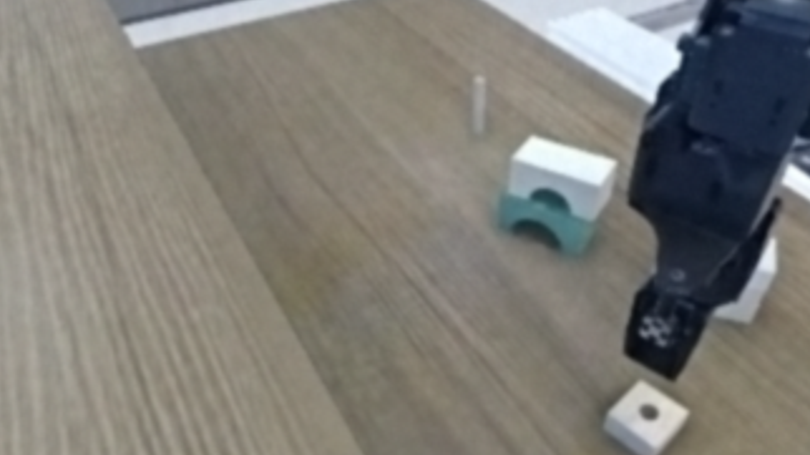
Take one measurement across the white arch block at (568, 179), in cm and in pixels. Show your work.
True size ≈ 6.7 cm
Opposite edges: (510, 160), (611, 193)
Size in pixels = √((611 − 510)² + (193 − 160)²) = 106 px
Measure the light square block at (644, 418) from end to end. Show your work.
True size ≈ 3.1 cm
Opposite edges: (619, 399), (671, 438)
Size in pixels = √((671 − 619)² + (438 − 399)²) = 65 px
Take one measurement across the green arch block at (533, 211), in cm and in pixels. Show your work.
True size ≈ 6.9 cm
Opposite edges: (499, 198), (593, 235)
Size in pixels = √((593 − 499)² + (235 − 198)²) = 101 px
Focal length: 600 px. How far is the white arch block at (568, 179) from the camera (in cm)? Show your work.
Distance = focal length × true size / size in pixels = 600 × 6.7 / 106 = 37.9 cm
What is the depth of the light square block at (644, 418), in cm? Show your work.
Distance = focal length × true size / size in pixels = 600 × 3.1 / 65 = 28.6 cm
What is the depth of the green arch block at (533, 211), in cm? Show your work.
Distance = focal length × true size / size in pixels = 600 × 6.9 / 101 = 41.0 cm
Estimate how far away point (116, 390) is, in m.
0.170
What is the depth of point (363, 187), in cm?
45.9
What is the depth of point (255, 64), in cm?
59.9
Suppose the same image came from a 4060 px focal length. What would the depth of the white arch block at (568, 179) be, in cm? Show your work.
Distance = focal length × true size / size in pixels = 4060 × 6.7 / 106 = 256.6 cm
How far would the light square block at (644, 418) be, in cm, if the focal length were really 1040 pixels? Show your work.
Distance = focal length × true size / size in pixels = 1040 × 3.1 / 65 = 49.6 cm
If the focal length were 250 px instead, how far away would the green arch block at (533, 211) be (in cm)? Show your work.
Distance = focal length × true size / size in pixels = 250 × 6.9 / 101 = 17.1 cm
